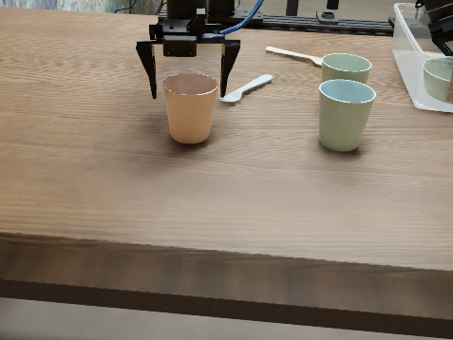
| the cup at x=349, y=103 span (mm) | 103 |
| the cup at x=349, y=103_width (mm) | 67 |
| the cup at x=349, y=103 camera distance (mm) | 679 |
